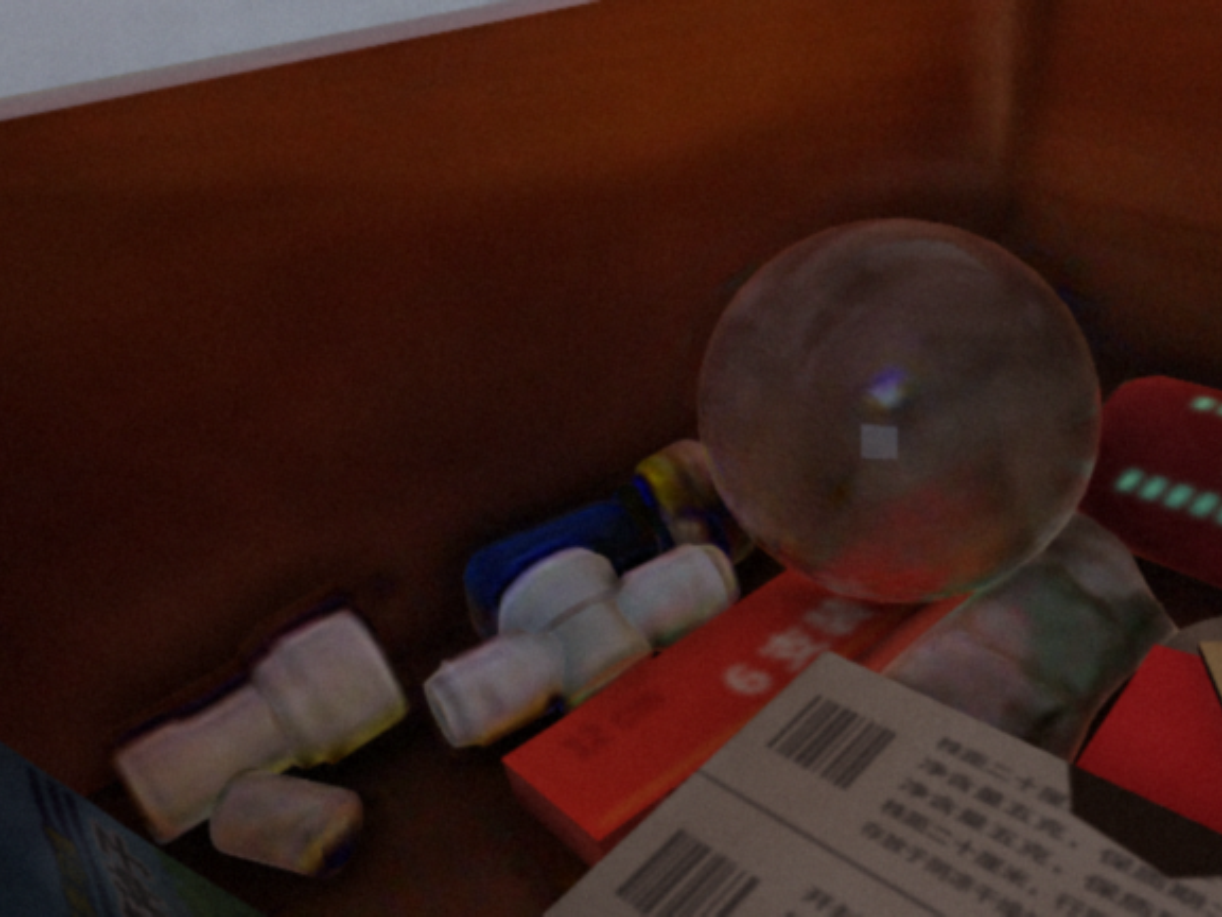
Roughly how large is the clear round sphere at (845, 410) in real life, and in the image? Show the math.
Actual size ≈ 5.9 cm
Edges: (697, 410), (1100, 410)
Apparent size = 1100 - 697 = 403 px
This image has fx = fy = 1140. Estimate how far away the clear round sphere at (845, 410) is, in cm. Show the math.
Distance = focal length × actual size / apparent size = 1140 × 5.9 / 403 = 16.7 cm
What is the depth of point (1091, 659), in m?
0.170
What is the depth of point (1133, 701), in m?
0.163
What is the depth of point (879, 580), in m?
0.170
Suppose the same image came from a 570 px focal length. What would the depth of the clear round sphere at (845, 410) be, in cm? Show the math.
Distance = focal length × actual size / apparent size = 570 × 5.9 / 403 = 8.3 cm
